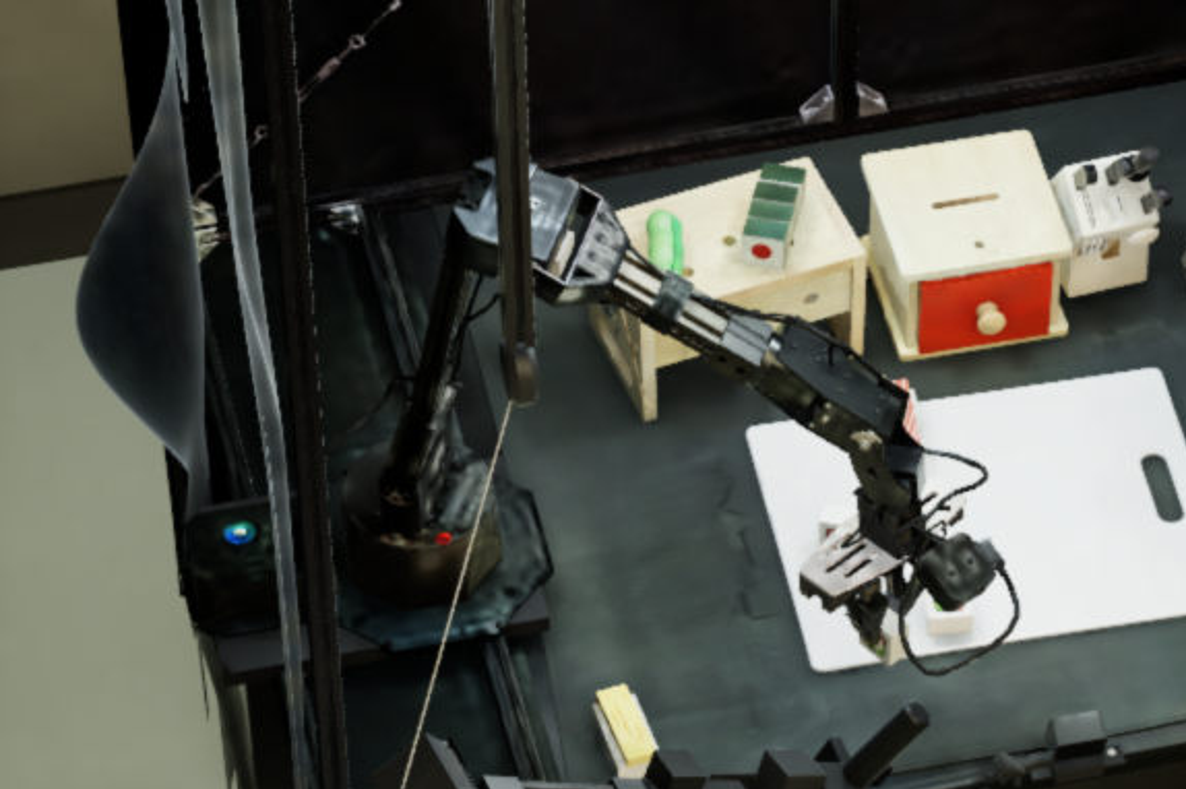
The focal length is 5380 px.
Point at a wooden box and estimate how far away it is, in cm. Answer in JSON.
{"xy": [941, 288], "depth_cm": 456.1}
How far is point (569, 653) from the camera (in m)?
4.398
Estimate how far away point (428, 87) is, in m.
4.672
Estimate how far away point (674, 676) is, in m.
4.383
